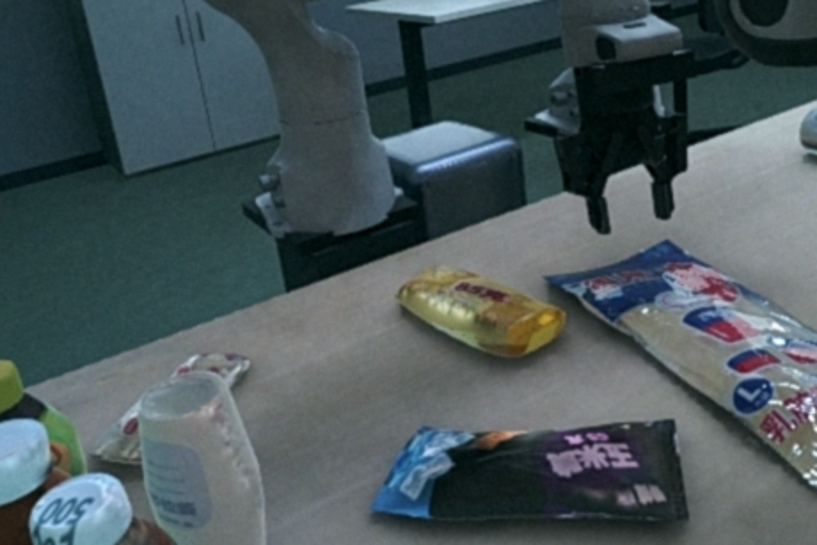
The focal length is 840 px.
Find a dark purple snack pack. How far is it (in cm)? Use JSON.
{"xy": [620, 462], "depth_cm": 55.2}
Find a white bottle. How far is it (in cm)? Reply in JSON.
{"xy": [190, 444], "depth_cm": 45.8}
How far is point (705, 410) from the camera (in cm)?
63.4
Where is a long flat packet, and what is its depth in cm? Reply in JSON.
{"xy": [739, 371], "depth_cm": 62.3}
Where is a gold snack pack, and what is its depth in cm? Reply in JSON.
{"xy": [478, 309], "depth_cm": 75.4}
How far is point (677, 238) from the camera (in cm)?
93.2
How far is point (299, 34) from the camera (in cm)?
96.0
